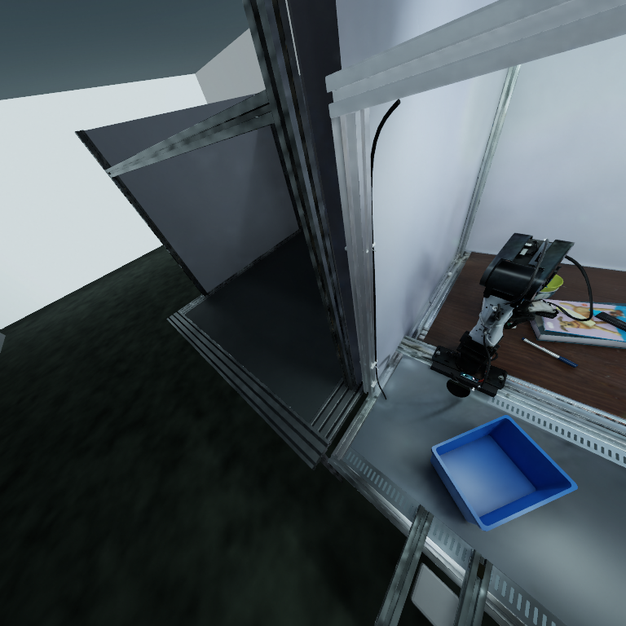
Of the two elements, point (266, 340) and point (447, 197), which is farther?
point (266, 340)

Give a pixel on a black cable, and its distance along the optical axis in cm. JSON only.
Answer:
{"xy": [374, 145], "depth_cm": 24.0}

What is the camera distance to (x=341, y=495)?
1123 mm

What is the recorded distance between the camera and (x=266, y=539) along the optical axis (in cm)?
106.9

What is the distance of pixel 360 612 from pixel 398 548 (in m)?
0.27

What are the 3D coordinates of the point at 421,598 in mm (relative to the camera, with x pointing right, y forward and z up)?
(217, 409, -571)

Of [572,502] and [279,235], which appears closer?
[572,502]

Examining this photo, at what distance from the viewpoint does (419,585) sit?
1.377ft

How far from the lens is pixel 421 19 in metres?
0.28

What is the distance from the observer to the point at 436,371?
0.72 metres

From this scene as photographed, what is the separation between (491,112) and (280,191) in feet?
4.30

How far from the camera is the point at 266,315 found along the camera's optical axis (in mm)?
1149

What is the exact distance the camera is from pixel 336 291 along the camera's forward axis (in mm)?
442

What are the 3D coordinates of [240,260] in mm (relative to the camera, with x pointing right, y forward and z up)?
(-565, 1585, 407)

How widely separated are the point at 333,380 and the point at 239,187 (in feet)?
4.62

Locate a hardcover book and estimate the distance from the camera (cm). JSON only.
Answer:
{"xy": [536, 330], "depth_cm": 72.2}

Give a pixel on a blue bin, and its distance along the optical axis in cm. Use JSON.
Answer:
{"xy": [482, 473], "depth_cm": 51.6}

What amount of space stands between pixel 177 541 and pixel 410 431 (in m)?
1.49

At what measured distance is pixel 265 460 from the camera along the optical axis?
132.2 cm

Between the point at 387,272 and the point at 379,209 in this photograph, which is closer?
the point at 379,209
